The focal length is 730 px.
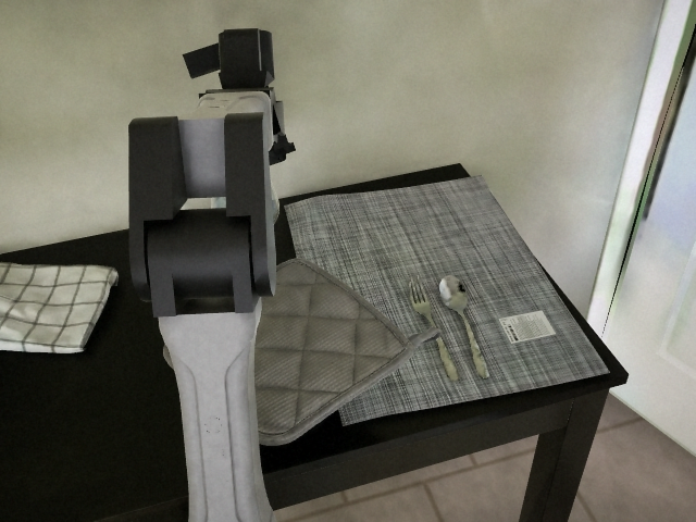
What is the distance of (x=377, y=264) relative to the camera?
3.456 ft

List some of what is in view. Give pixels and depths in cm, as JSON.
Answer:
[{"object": "silver spoon", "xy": [452, 296], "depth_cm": 99.3}, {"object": "silver fork", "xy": [424, 306], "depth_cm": 98.1}, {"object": "white checked towel", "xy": [37, 324], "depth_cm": 96.7}]

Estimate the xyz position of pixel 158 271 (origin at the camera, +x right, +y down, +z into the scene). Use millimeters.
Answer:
(-124, 7, 477)

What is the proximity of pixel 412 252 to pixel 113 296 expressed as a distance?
0.429 metres

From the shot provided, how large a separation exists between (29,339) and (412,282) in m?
0.505

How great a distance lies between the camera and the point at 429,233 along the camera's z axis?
3.628 ft

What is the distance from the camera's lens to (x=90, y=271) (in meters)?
1.023

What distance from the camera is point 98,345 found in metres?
0.951

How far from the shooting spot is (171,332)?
0.488 m

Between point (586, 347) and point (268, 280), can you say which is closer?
point (268, 280)

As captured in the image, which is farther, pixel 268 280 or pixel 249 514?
pixel 249 514

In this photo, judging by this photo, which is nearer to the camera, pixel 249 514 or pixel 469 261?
pixel 249 514

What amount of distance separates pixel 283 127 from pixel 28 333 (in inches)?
18.45

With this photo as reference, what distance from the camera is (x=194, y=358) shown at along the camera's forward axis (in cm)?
49.2

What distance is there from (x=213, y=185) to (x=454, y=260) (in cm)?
58.9

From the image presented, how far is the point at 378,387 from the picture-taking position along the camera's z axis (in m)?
0.875

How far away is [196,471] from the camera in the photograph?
511 millimetres

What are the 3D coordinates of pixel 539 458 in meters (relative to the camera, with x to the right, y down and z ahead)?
(0.274, 0.282, 1.046)
